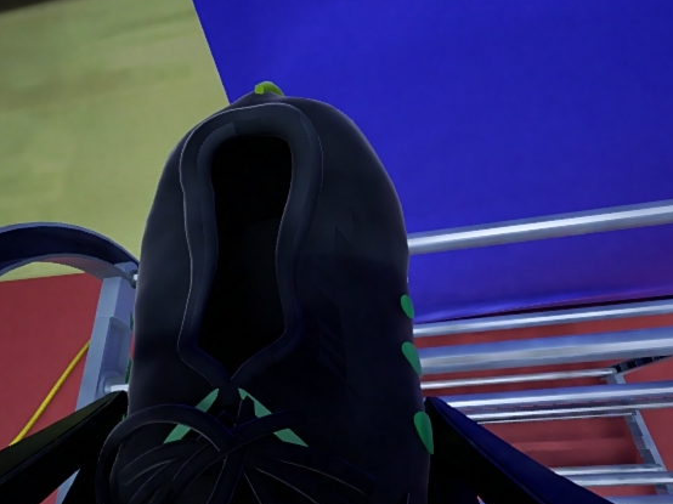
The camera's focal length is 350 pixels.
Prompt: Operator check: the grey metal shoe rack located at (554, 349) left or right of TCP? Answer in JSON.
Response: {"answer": "right"}

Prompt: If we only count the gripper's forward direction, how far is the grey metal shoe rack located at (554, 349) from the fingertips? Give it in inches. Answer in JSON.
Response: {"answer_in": 2.2}

